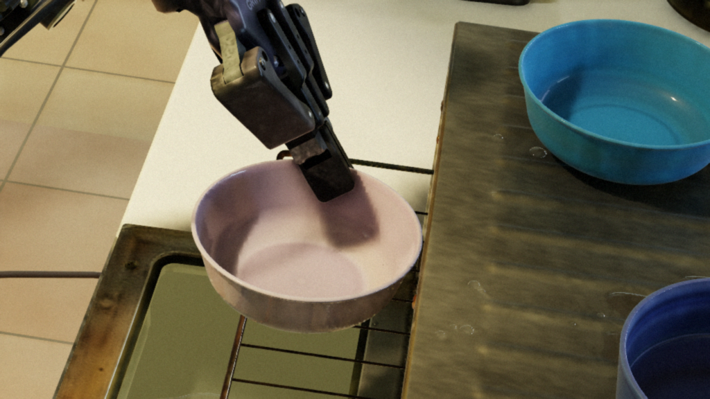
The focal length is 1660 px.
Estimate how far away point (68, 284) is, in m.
2.54
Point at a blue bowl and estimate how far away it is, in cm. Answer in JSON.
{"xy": [655, 78], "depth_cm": 89.3}
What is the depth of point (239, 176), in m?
0.87
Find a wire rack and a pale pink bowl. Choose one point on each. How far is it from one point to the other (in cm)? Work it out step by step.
Wire rack: pixel (229, 379), depth ~ 85.6 cm
Pale pink bowl: pixel (313, 254), depth ~ 88.0 cm
Difference in the image plane ~ 7.6 cm
Depth difference = 88.0 - 85.6 = 2.4 cm
Total distance = sqrt(difference in the image plane**2 + depth difference**2) = sqrt(7.6**2 + 2.4**2) = 8.0 cm
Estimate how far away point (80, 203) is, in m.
2.70
